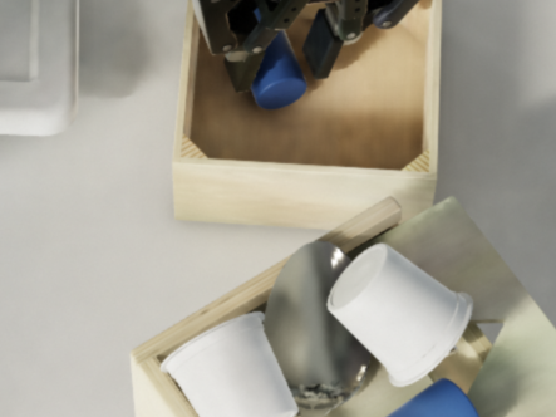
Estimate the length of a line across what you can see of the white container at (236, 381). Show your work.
True size ≈ 4.1 cm
Endpoints: (190, 402), (278, 363)
Size in pixels = √((278 - 190)² + (402 - 363)²) = 96 px
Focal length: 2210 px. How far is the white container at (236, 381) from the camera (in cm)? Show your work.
Depth = focal length · true size / size in pixels = 2210 · 4.1 / 96 = 94.4 cm
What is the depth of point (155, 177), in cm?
116.4
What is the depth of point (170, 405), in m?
0.948
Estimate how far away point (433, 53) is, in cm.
112.1
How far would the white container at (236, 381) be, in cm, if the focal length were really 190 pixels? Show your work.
Depth = focal length · true size / size in pixels = 190 · 4.1 / 96 = 8.1 cm
